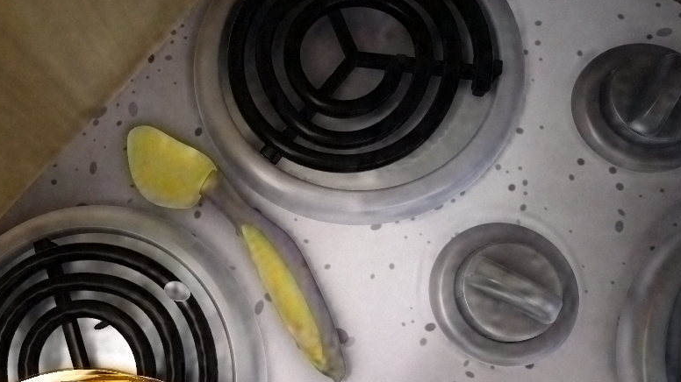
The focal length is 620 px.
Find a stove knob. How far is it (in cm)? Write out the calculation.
Pixel: (634, 105)
Edge pixels: (651, 54), (651, 148)
Size in the image = 148 - 54 = 94 px
Physical size: about 3.7 cm
Distance from the camera = focal length * physical size / size in the image = 620 * 3.7 / 94 = 24.4 cm
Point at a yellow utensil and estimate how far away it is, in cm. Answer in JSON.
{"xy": [284, 267], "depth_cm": 23.7}
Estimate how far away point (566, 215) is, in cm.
24.0
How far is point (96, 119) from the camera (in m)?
0.269
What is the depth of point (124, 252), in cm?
23.4
